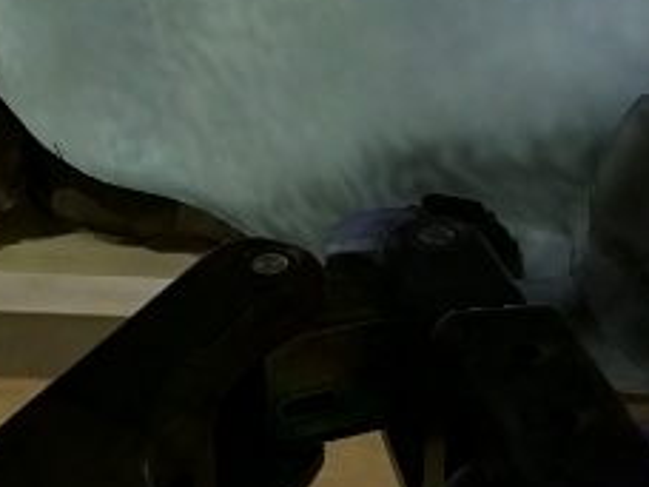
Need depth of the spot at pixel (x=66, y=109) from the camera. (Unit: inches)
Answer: 6.9 inches
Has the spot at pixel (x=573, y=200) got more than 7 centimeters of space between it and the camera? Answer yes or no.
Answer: yes
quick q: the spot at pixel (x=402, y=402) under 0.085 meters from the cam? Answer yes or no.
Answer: no
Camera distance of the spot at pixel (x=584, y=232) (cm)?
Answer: 12.8 centimeters
